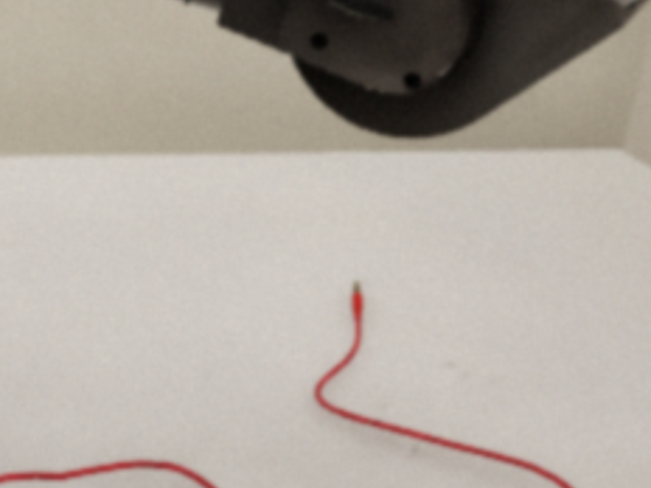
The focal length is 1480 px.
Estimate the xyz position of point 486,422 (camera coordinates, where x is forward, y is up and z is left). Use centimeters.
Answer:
(67.5, -7.8, -6.9)

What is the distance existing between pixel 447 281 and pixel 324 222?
0.293ft

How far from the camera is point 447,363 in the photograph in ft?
2.374

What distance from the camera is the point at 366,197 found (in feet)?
3.016

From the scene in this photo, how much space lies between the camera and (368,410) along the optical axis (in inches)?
26.19

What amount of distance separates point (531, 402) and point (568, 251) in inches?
8.04

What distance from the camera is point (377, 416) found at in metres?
0.662

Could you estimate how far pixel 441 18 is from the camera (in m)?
0.316

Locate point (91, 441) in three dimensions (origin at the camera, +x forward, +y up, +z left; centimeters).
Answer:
(59.8, -8.1, 9.5)

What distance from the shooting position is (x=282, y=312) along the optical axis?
29.34 inches

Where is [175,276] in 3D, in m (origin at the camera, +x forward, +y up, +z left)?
(0.765, -0.017, 0.077)

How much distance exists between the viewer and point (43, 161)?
0.892m

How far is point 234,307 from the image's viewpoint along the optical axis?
0.742 metres

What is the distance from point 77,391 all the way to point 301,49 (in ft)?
1.116

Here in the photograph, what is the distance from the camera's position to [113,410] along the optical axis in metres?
0.625
